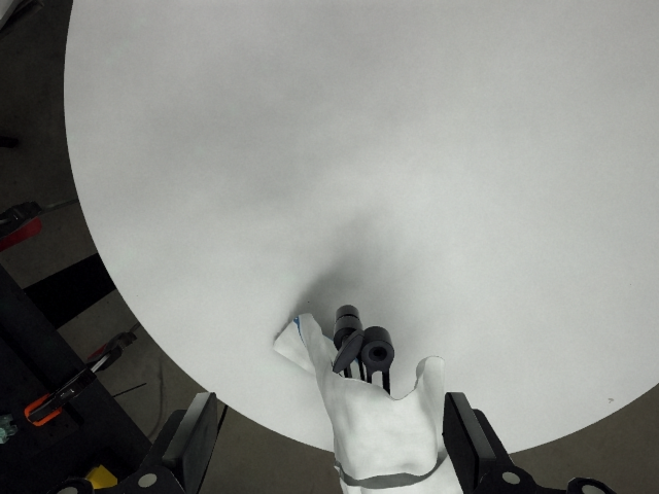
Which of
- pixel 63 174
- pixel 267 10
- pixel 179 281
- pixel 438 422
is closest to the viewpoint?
pixel 438 422

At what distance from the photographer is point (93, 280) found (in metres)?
0.755

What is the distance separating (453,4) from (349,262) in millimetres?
323

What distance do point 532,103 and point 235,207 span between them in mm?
379

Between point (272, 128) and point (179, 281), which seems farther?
point (179, 281)

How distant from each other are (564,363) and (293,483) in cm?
118.7

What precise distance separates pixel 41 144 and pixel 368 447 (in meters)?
1.332

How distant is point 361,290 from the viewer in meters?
0.582

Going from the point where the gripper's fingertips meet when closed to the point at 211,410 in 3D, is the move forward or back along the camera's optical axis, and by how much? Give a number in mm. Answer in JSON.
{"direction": "back", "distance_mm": 21}

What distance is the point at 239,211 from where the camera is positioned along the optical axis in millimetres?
562

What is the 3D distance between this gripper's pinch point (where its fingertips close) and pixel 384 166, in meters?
0.402

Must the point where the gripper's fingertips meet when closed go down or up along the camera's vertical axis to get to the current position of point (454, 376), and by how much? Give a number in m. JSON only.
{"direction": "down", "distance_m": 0.119}

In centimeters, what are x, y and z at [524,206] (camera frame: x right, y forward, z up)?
(24.1, 54.9, 5.0)

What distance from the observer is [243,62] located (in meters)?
0.520

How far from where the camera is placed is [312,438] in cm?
63.8

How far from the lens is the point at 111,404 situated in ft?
1.811

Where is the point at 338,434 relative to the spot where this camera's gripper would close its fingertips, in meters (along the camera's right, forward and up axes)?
(0.007, 0.188, -0.097)

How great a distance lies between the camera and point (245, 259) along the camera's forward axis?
577 millimetres

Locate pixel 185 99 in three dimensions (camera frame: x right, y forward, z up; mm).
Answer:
(-172, 532, 177)

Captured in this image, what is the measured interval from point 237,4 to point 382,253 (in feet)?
1.113

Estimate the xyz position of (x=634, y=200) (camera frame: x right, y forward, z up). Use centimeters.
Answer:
(37.4, 54.3, 5.7)

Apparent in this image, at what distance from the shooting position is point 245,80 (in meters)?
0.524

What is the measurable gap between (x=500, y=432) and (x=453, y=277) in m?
0.243

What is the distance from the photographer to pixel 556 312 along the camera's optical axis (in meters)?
0.581

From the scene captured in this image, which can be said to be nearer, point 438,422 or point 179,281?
point 438,422

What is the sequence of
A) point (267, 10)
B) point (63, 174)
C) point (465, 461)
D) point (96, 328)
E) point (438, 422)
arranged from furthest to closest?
point (96, 328), point (63, 174), point (267, 10), point (438, 422), point (465, 461)
